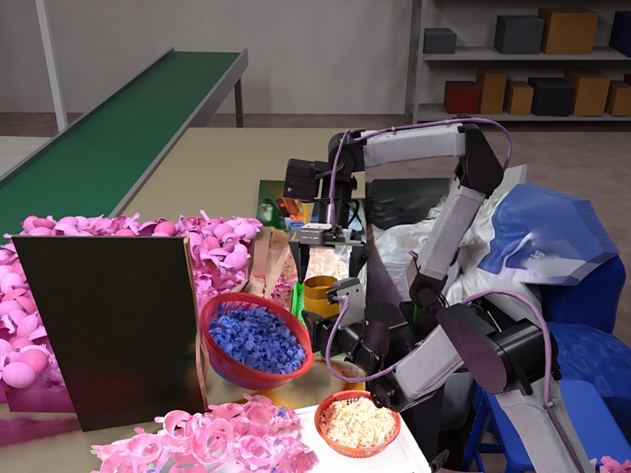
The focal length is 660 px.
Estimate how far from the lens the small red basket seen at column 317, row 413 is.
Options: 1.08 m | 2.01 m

1.08 m

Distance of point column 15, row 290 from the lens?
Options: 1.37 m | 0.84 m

1.37 m

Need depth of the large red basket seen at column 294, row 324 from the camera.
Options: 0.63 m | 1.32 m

1.32 m

